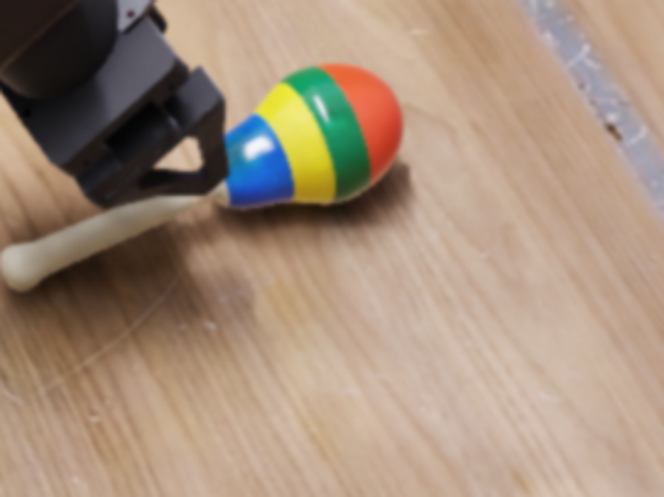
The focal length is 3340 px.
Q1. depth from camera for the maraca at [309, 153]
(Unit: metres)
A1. about 1.4 m

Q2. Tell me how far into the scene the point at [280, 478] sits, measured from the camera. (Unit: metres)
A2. about 1.4 m

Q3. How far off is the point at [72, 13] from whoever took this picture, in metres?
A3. about 1.3 m

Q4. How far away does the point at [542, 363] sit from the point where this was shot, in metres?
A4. about 1.4 m

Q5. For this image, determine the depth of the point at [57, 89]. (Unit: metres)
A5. about 1.3 m

